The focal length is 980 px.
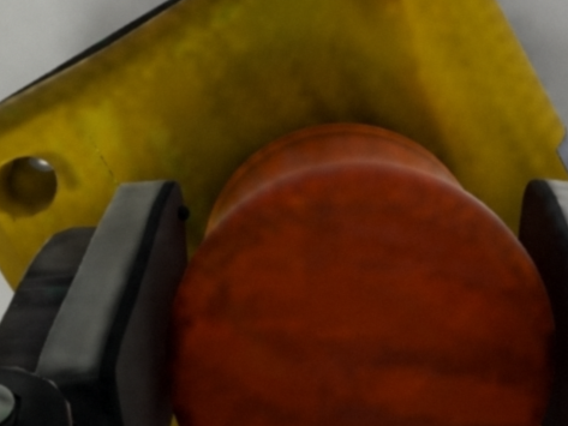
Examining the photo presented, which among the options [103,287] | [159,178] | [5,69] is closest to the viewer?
[103,287]

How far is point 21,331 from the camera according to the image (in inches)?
3.46

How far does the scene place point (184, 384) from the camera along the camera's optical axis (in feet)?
0.297

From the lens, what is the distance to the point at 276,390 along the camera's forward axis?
0.088m

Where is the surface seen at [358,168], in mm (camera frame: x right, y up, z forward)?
(7, 4, 88)

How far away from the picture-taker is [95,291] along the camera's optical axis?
0.085 m

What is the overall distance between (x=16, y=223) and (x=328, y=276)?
56 mm

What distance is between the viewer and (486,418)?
0.089 metres

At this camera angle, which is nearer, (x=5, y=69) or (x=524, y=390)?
(x=524, y=390)

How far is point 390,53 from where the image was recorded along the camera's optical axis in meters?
0.120

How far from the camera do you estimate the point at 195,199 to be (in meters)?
0.123

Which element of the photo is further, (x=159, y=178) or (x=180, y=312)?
(x=159, y=178)

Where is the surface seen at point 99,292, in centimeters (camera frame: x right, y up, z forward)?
(-1.6, -0.7, 8.5)

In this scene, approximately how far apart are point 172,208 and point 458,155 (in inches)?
1.55

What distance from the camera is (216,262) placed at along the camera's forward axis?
0.289 ft

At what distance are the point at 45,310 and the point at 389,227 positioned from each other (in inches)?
1.27

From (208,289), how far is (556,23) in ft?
0.412

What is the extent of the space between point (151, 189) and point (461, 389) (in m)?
0.038

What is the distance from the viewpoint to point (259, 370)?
0.088 meters

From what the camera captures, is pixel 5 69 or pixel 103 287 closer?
pixel 103 287

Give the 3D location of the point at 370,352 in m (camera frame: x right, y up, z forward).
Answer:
(0.008, -0.012, 0.087)

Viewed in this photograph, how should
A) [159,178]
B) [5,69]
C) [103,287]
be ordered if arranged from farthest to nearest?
[5,69]
[159,178]
[103,287]
